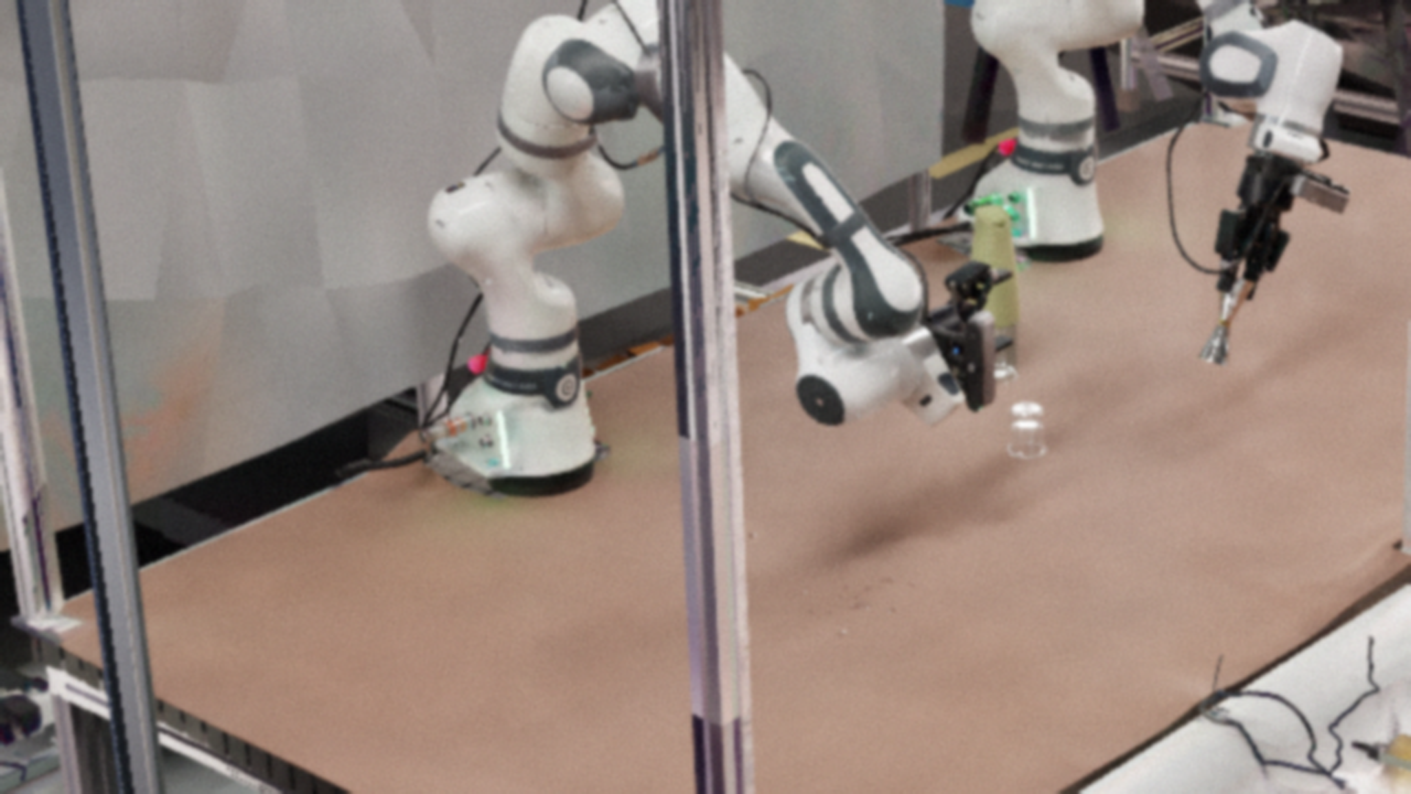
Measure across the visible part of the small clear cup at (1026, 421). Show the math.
Real size ≈ 7.3 cm
Endpoints: (1026, 401), (1026, 458)
Size in pixels = 458 − 401 = 57 px
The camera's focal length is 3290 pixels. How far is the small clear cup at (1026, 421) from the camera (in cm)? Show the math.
Distance = focal length × real size ÷ size in pixels = 3290 × 7.3 ÷ 57 = 421.4 cm
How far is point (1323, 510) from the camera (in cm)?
406.8
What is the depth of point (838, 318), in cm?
382.4
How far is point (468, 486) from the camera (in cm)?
426.6
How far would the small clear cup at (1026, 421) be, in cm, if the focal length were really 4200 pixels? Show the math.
Distance = focal length × real size ÷ size in pixels = 4200 × 7.3 ÷ 57 = 537.9 cm
